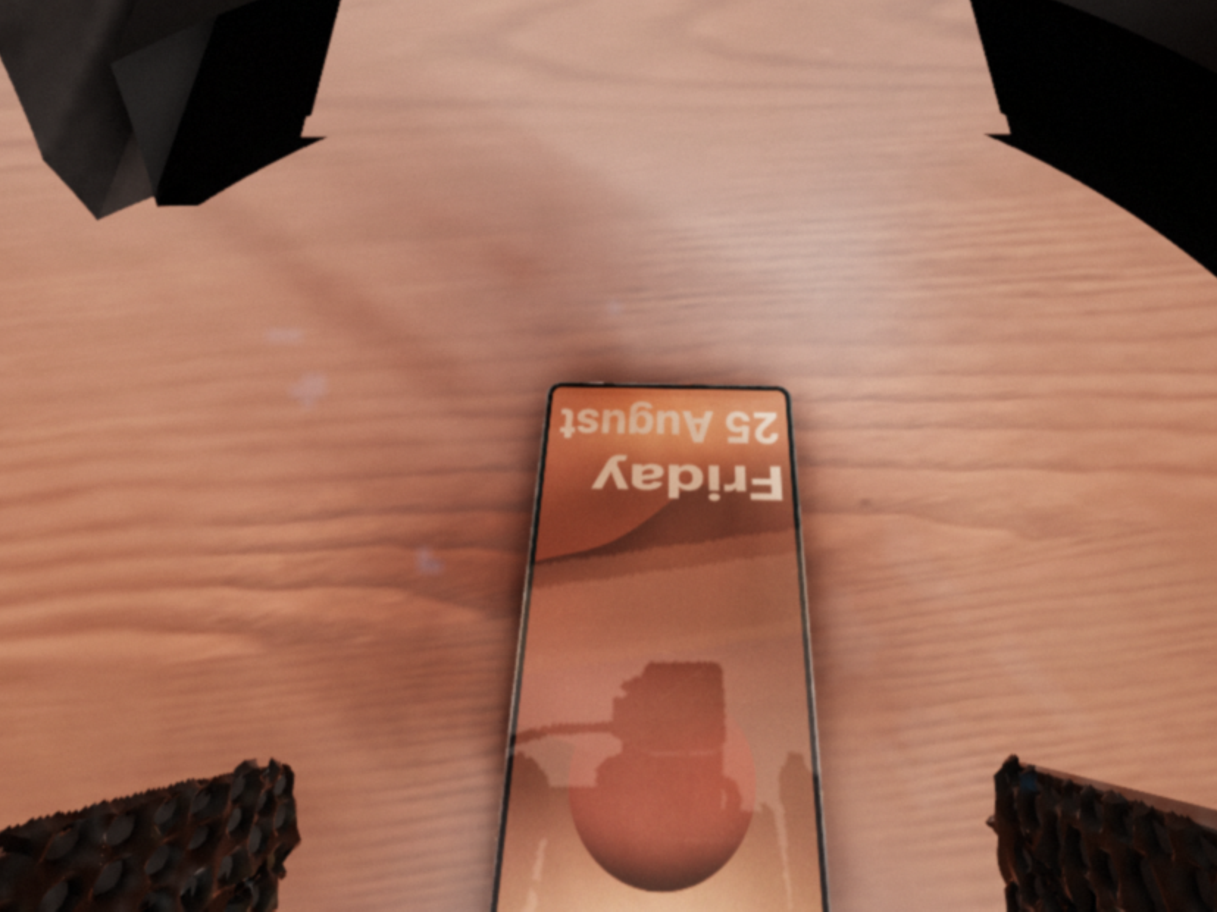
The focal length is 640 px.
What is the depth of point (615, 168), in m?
0.254
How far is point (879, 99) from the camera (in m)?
0.271
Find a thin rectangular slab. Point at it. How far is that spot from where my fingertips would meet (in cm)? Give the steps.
Where the fingertips would meet: pixel (638, 817), depth ≈ 8.9 cm
Thin rectangular slab: pixel (706, 808), depth ≈ 15.2 cm
Ahead = object depth - fingertip depth = 15.2 - 8.9 = 6.3 cm
Right of the fingertips ≈ 1.3 cm
Down from the fingertips ≈ 3.5 cm
Straight-line distance = √(ahead² + right² + down²) = √(6.3² + 1.3² + 3.5²) = 7.3 cm
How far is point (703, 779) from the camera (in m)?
0.155
